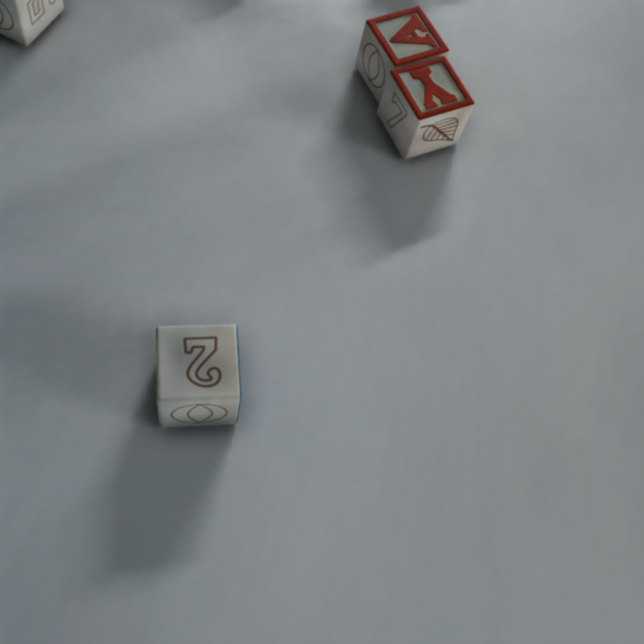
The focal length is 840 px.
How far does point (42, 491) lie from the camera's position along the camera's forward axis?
30.9 cm

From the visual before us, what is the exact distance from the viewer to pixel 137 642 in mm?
292

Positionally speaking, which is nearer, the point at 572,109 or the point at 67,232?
the point at 67,232

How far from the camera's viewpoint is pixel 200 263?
0.359 meters

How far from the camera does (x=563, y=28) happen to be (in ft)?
1.481

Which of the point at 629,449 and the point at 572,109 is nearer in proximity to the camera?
the point at 629,449

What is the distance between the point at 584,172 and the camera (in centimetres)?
41.0

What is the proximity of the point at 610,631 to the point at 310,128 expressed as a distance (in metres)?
0.251

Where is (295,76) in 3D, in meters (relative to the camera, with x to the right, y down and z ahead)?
(-0.013, -0.120, 0.411)

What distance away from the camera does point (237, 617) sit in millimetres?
300

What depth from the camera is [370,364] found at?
35.0 cm

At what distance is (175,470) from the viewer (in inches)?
12.57

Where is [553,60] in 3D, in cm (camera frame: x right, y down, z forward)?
(12.1, -13.6, 44.0)

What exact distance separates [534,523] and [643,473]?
0.054 m

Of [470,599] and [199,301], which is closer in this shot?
[470,599]

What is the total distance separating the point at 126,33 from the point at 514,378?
24.6 centimetres

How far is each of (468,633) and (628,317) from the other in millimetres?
159
